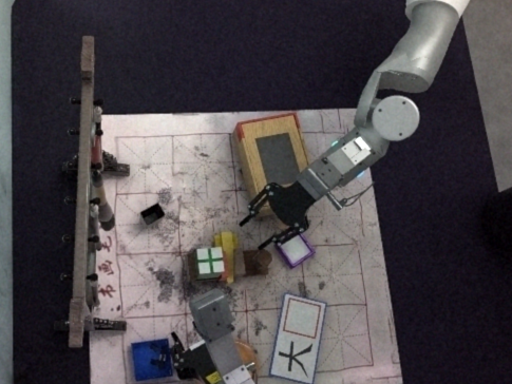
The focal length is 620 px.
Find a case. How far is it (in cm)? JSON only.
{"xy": [240, 145], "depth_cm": 105.7}
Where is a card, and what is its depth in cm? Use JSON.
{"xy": [308, 311], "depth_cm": 102.5}
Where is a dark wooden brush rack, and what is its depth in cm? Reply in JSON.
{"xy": [82, 268], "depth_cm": 66.5}
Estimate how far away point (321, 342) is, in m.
1.019
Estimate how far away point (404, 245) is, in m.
1.081
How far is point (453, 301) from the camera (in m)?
1.065
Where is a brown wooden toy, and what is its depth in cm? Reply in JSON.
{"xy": [260, 267], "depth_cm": 100.2}
